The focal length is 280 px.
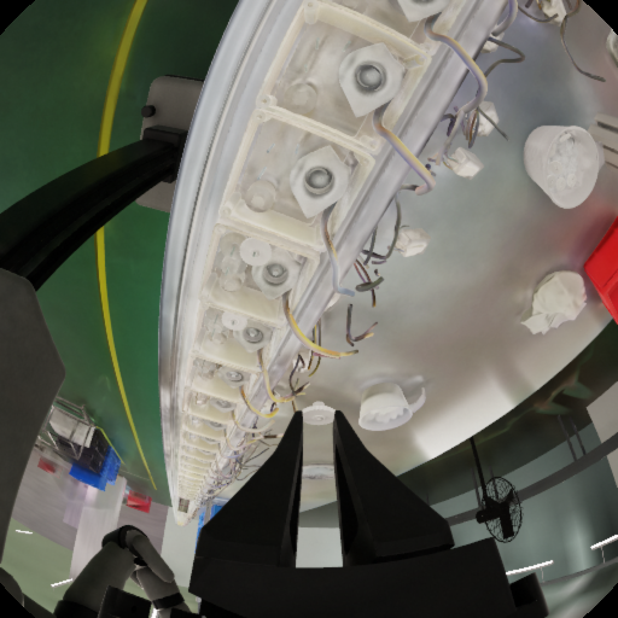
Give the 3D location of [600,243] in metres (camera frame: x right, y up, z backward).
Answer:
(0.463, 0.105, -0.272)

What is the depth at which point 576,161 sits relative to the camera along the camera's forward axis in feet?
0.617

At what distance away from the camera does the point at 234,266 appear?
0.145 meters

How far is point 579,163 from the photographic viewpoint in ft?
0.616

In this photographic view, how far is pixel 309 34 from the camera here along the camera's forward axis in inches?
3.18

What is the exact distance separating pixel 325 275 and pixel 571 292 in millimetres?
394

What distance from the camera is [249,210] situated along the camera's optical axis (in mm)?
129

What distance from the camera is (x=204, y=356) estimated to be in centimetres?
18.2

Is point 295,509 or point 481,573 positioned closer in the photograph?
point 481,573

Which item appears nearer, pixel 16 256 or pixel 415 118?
pixel 415 118

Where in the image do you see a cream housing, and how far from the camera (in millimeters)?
[362, 60], 78 millimeters

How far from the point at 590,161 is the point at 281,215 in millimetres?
346

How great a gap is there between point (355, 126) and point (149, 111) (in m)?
0.870

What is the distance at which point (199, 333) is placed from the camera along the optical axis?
0.617ft

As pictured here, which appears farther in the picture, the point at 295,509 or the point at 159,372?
the point at 159,372

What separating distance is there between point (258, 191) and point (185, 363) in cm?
16.5

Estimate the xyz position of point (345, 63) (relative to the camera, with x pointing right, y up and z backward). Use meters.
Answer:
(0.014, 0.093, -0.079)

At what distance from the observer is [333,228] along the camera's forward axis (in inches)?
4.91
